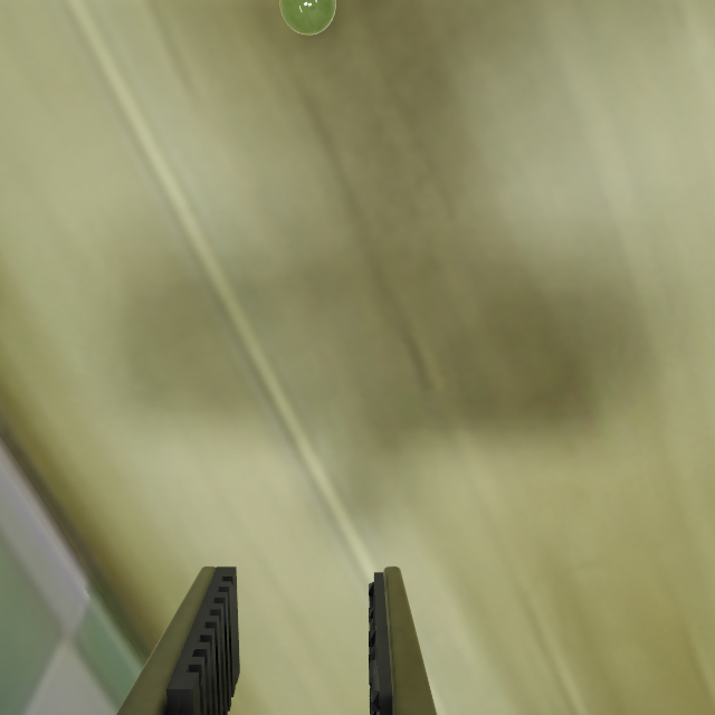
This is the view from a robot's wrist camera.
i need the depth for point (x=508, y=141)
About 189 millimeters from the camera.
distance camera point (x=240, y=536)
Looks like 242 millimeters.
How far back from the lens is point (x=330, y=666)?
I'd say 256 millimeters.
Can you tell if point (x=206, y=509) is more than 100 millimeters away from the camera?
Yes.
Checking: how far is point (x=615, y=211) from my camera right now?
Looks like 192 millimeters.
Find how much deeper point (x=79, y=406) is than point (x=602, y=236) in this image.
Roughly 39 millimeters farther from the camera.
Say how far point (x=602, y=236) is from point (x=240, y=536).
My estimate is 154 millimeters.
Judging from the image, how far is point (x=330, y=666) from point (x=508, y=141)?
Approximately 194 millimeters.
